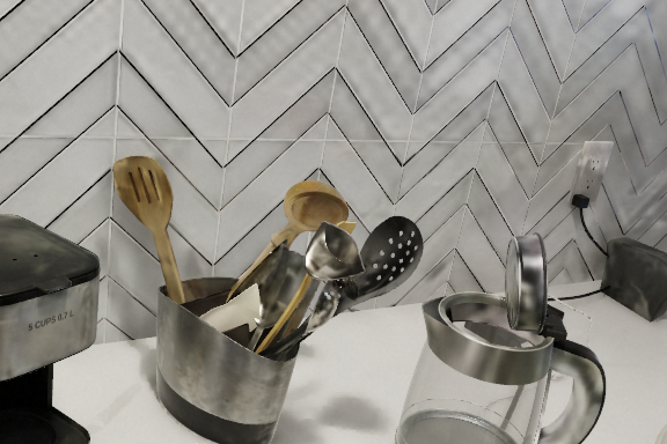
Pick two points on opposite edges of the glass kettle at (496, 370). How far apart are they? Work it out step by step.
Real size ≈ 20.6 cm
Edge pixels: (420, 355), (605, 393)
Apparent size = √((605 − 420)² + (393 − 355)²) = 189 px
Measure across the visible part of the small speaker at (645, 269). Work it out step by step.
Real size ≈ 12.5 cm
Edge pixels: (623, 305), (658, 249)
Apparent size = √((658 − 623)² + (305 − 249)²) = 66 px
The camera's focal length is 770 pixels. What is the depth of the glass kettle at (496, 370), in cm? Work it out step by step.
Distance = focal length × real size / apparent size = 770 × 20.6 / 189 = 83.9 cm
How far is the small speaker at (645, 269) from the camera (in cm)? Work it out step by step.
Distance = focal length × real size / apparent size = 770 × 12.5 / 66 = 145.8 cm
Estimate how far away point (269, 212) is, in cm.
111.6
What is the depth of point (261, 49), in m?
1.00
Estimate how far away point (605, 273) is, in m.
1.55
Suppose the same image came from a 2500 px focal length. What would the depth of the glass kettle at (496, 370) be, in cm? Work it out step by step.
Distance = focal length × real size / apparent size = 2500 × 20.6 / 189 = 272.5 cm
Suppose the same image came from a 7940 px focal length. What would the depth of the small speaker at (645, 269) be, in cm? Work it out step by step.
Distance = focal length × real size / apparent size = 7940 × 12.5 / 66 = 1503.8 cm
